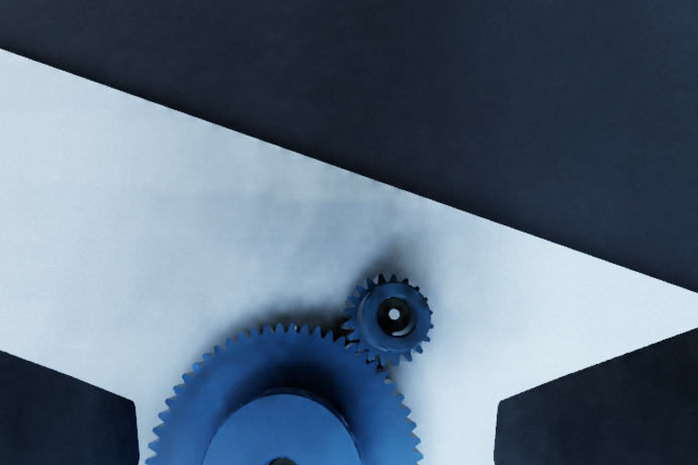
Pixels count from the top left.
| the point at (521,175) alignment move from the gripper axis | 0.065 m right; 0.036 m up |
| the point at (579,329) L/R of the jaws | Right |
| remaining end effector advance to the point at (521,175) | 0.070 m |
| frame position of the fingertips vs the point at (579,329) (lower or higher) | Lower |
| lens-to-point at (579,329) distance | 0.111 m |
